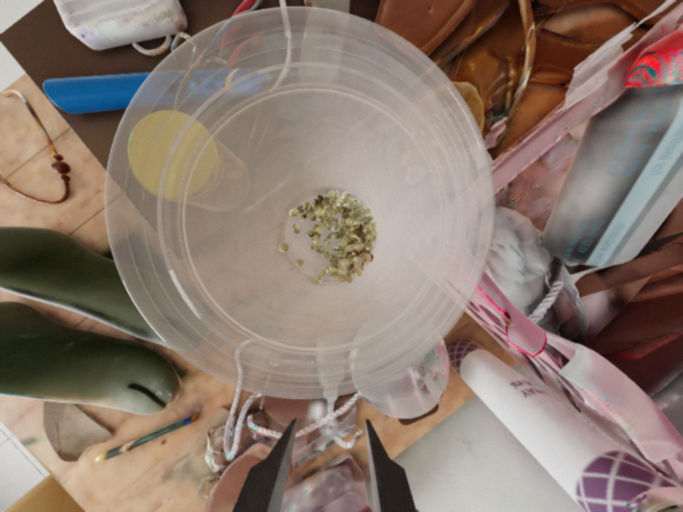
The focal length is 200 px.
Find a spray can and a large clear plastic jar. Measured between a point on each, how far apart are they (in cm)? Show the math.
Spray can: pixel (563, 434), depth ≈ 13.7 cm
Large clear plastic jar: pixel (168, 175), depth ≈ 7.2 cm
Gap in the image plane ≈ 26.5 cm
Depth gap = 13.7 - 7.2 = 6.5 cm
Straight-line distance = √(gap in the image plane² + depth gap²) = √(26.5² + 6.5²) = 27.3 cm
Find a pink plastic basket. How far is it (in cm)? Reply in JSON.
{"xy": [653, 431], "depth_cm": 9.6}
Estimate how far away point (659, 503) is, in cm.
9.9
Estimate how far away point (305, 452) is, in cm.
26.2
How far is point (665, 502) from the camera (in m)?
0.098
